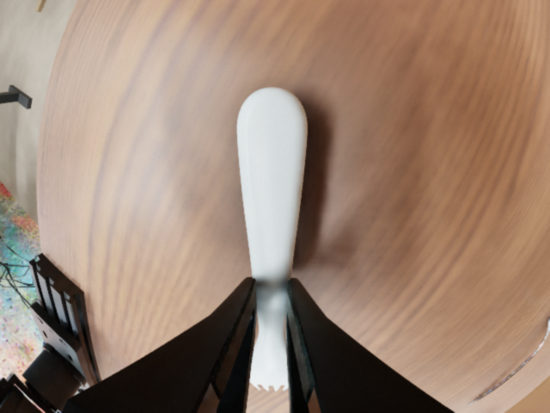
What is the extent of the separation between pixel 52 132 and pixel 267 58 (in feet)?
0.449

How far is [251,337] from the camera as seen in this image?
0.251ft

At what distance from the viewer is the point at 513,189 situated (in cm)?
7.9

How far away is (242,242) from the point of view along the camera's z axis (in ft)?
0.346

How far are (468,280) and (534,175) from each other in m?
0.070

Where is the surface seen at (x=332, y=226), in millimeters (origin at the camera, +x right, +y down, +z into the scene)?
(24, 8, 98)

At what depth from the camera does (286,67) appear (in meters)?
0.078

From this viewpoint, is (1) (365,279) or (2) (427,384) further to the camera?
(2) (427,384)

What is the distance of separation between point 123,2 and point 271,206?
124 millimetres

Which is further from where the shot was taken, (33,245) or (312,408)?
(33,245)

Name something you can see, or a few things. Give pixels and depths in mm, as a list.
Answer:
- white plastic fork (270, 249): 82 mm

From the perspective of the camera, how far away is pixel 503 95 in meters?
0.065

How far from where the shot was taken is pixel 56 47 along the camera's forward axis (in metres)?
0.744

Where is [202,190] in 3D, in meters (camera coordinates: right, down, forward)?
(-0.031, -0.007, 0.099)

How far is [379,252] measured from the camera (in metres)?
0.099

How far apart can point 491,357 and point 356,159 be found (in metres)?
0.227

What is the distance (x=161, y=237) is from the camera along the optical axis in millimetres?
111

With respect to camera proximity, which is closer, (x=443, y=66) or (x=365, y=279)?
(x=443, y=66)
